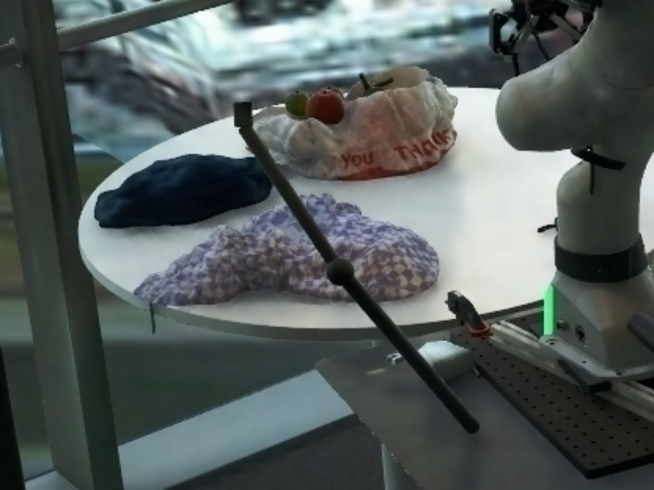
What's the camera's distance to the blue cloth at x=205, y=192? Report lengths in centimetres.
Answer: Relative to the camera, the blue cloth at x=205, y=192 sits at a depth of 386 cm.
Depth-wise, which is further back, the purple patterned cloth at x=269, y=264 or the point at x=418, y=80?
Answer: When the purple patterned cloth at x=269, y=264 and the point at x=418, y=80 are compared by camera distance, the farther is the point at x=418, y=80.
Need depth of the red fruit at x=321, y=101 from the camera. Report lengths in centimetres.
Answer: Measured from the camera, the red fruit at x=321, y=101 is 398 cm away.
